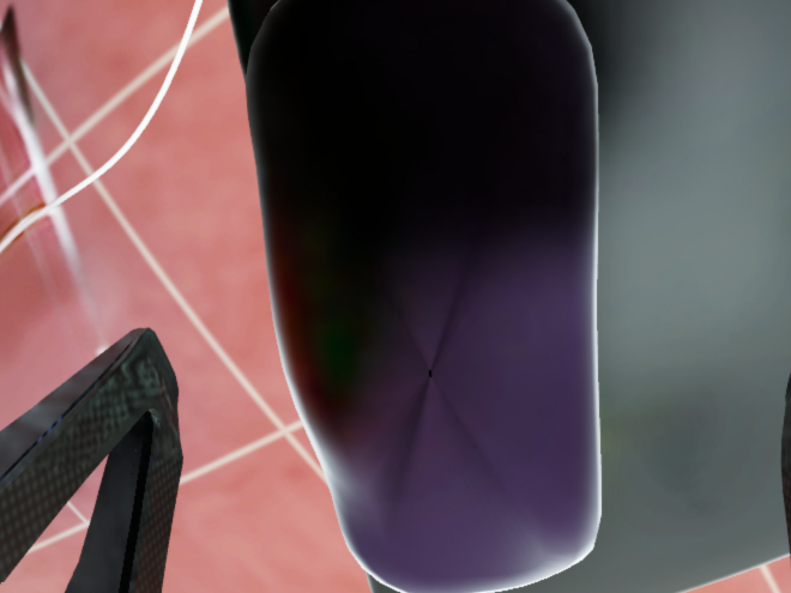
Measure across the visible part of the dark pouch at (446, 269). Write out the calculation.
Physical size ~ 8.1 cm
Endpoints: (269, 291), (597, 251)
Apparent size = sqrt((597 - 269)**2 + (291 - 251)**2) = 330 px
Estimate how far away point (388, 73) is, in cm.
14.2
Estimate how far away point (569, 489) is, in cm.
18.6
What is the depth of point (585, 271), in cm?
17.3
